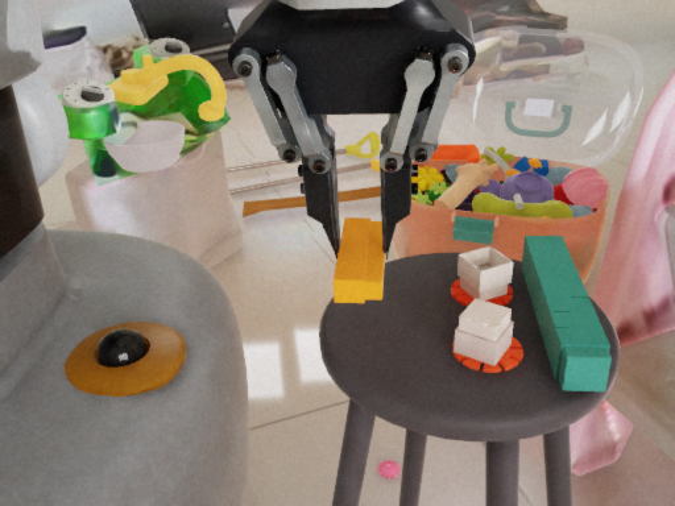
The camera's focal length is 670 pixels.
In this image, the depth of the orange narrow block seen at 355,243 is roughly thirty-three centimetres.
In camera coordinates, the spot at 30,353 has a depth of fifty-three centimetres.
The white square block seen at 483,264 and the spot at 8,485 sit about thirty-three centimetres from each other.
